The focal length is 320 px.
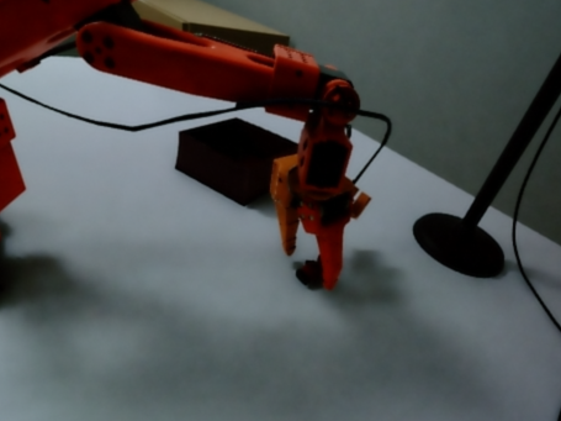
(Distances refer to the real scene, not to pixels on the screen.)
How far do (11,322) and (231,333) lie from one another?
0.149 m

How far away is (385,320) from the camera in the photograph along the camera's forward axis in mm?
281

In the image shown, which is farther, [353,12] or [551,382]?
[353,12]

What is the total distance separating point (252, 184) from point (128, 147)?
8.09 inches

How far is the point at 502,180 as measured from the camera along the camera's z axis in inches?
13.05

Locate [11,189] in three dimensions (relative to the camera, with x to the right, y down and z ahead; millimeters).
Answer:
(-204, -16, 266)

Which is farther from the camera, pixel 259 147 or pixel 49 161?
pixel 259 147

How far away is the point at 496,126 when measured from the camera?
29.23 inches

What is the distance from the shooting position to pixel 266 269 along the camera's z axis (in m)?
0.313

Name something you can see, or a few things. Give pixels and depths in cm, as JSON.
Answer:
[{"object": "dark red box", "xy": [227, 151], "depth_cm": 50.6}]

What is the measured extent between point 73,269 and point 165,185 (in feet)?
0.491

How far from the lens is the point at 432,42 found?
0.827m

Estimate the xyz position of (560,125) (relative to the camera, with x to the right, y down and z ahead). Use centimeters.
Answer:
(62.0, -18.8, 63.8)

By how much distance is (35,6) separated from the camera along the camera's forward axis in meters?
0.173

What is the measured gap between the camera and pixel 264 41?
46.93 inches

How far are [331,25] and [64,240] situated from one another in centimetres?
110.7

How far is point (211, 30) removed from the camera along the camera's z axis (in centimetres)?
107.2

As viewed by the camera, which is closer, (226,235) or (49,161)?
(226,235)
